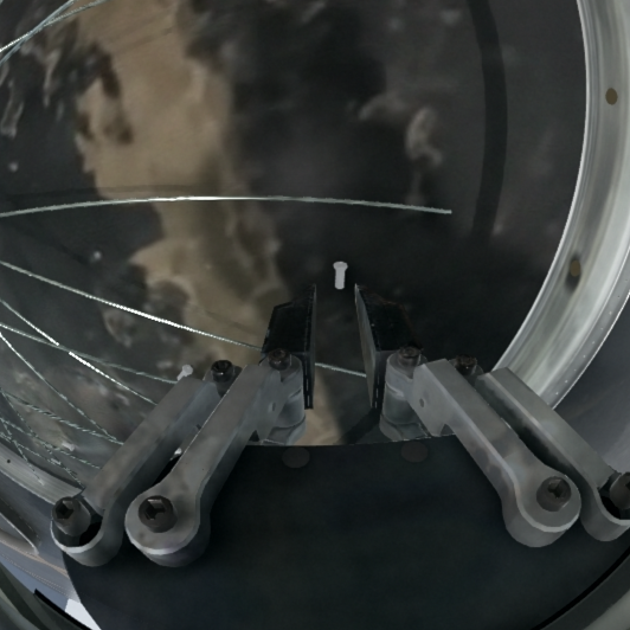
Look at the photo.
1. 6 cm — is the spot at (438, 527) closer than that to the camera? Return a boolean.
True
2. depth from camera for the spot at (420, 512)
About 4.0 cm
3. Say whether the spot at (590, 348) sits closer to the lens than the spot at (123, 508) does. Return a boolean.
False
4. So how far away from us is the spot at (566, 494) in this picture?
About 3.0 cm
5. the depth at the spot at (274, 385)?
About 6.3 cm
